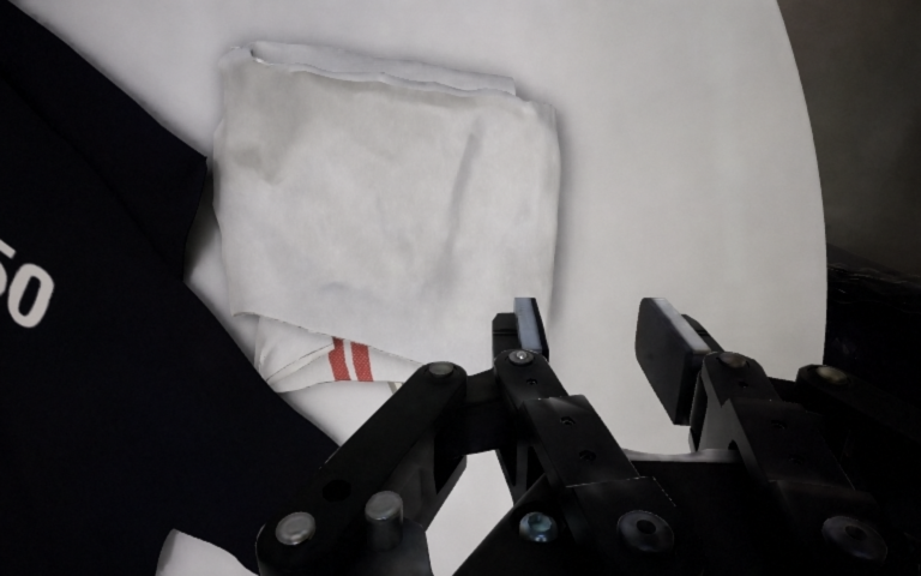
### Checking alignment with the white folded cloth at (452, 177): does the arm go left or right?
Left.

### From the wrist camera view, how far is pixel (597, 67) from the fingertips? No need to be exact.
13 cm.

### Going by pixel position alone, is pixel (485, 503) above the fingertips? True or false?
False.

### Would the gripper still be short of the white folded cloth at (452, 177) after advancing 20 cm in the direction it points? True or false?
False.

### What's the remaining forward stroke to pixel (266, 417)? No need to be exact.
11 cm.

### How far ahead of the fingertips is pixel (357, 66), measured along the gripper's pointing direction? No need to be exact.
11 cm.

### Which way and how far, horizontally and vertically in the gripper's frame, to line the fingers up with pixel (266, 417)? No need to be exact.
Left by 16 cm; down by 12 cm.

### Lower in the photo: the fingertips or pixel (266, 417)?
Pixel (266, 417).

